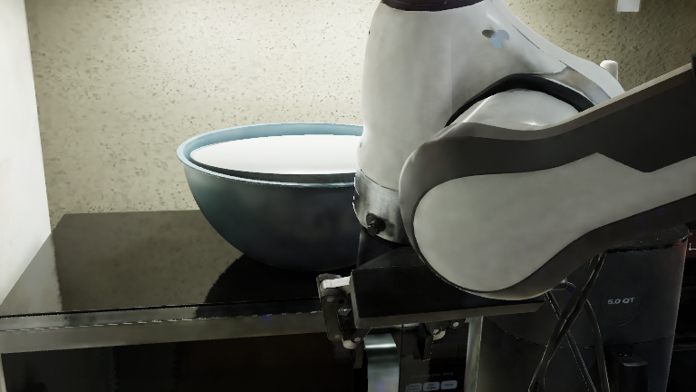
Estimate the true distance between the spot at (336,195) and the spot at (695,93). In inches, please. Looks like 15.1 in.
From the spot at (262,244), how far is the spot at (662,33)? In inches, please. About 29.4 in, straight-line.
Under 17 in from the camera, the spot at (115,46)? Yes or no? no
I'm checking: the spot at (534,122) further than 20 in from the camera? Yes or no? no
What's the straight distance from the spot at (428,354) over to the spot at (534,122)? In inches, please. Approximately 13.2 in.
